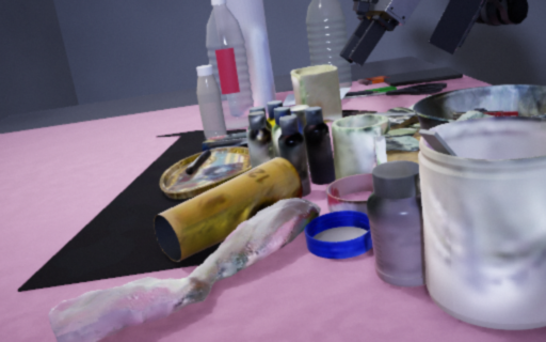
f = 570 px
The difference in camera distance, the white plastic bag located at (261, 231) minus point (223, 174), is -264 mm.
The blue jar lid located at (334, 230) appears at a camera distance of 580 mm.
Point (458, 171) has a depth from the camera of 373 mm.
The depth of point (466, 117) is 586 mm.
